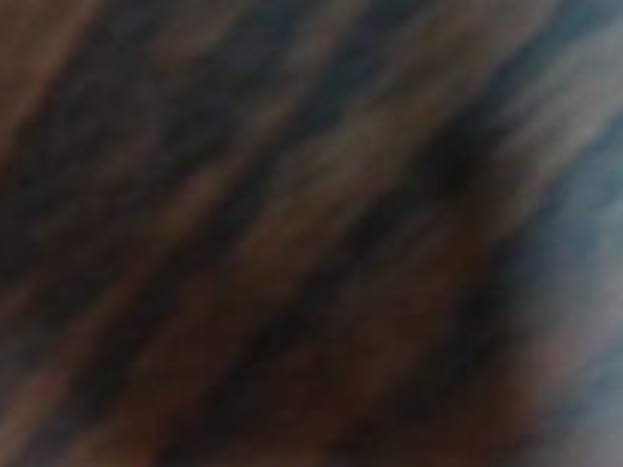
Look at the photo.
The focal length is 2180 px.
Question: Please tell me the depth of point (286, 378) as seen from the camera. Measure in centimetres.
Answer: 12.8

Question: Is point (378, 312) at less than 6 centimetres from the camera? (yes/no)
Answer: No.

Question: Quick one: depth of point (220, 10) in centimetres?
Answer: 11.4

